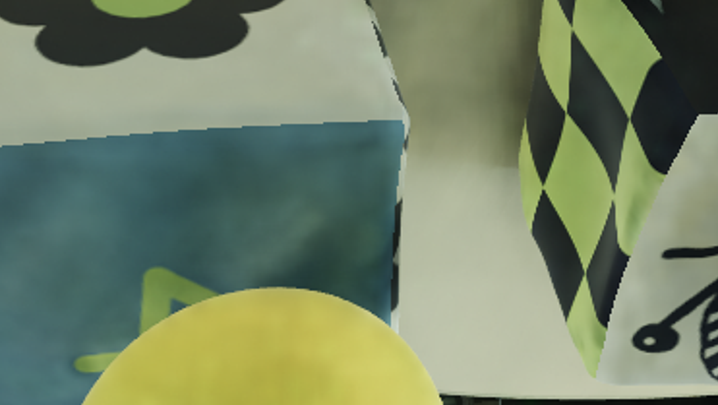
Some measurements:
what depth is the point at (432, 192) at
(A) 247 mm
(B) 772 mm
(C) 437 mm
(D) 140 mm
A
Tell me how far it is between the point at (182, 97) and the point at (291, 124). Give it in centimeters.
1.6 cm.
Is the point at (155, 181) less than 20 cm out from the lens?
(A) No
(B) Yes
B
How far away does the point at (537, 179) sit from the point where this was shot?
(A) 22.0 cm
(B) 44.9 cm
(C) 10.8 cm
A
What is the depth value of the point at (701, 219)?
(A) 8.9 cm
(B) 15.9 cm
B
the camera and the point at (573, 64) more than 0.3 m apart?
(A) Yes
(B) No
B
